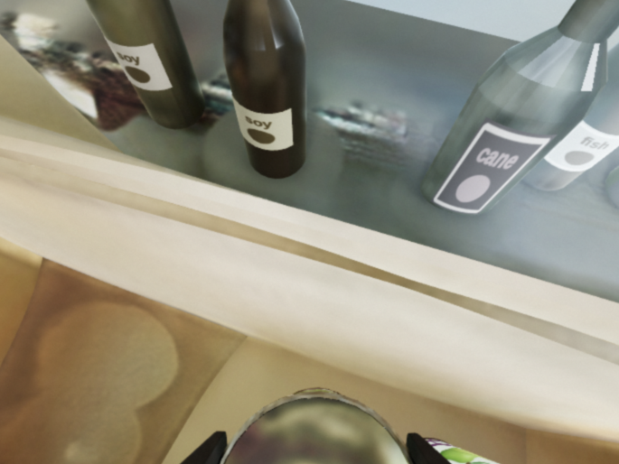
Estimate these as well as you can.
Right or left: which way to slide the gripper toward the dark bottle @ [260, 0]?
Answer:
left
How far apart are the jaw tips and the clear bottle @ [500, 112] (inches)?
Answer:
8.8 inches
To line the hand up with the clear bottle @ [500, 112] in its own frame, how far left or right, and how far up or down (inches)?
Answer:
4.6 inches to the right, 4.4 inches up
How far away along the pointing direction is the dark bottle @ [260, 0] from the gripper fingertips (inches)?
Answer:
5.8 inches
